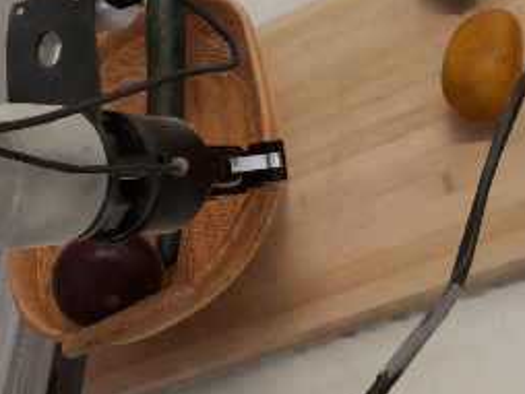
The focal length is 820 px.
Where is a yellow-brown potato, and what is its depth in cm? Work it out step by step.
Location: (472, 95)
Edge pixels: (457, 117), (507, 10)
Size in pixels = sqrt((507 - 457)^2 + (117 - 10)^2) = 118 px
True size ≈ 9.3 cm
Distance = focal length * true size / size in pixels = 820 * 9.3 / 118 = 64.6 cm
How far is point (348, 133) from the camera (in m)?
0.71
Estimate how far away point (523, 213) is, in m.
0.58
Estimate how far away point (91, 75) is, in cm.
43.8
